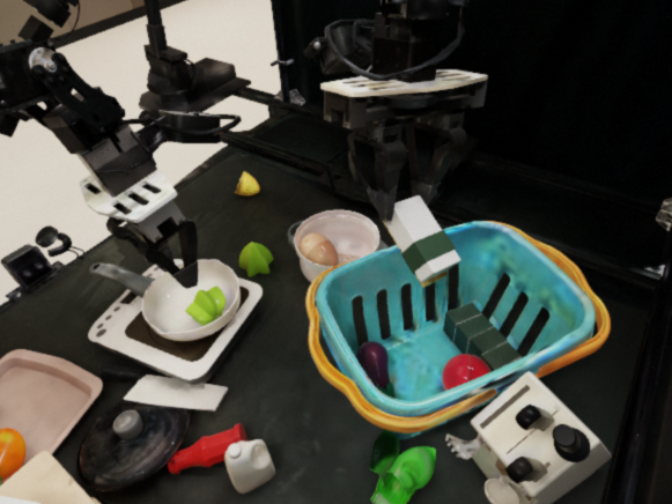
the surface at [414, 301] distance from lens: 54 cm.
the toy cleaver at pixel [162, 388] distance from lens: 51 cm.
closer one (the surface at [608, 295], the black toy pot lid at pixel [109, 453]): The black toy pot lid at pixel [109, 453].
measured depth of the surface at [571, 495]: 43 cm.
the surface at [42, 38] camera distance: 76 cm.
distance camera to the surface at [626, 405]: 49 cm.
